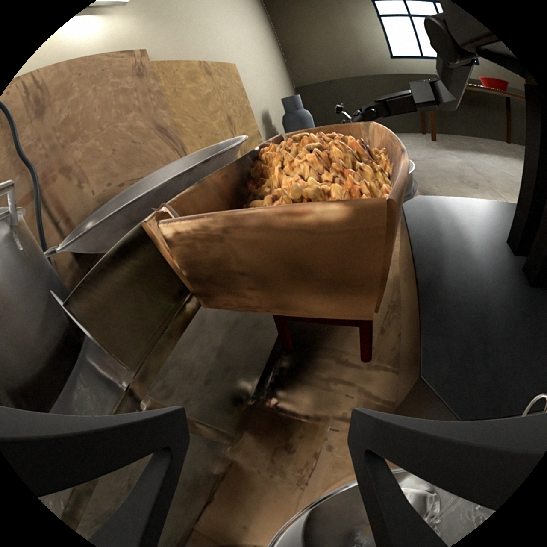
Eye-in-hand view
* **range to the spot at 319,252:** 194 mm
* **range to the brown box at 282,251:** 207 mm
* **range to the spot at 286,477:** 334 mm
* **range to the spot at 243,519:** 266 mm
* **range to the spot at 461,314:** 259 mm
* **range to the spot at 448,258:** 347 mm
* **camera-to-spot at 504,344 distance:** 191 mm
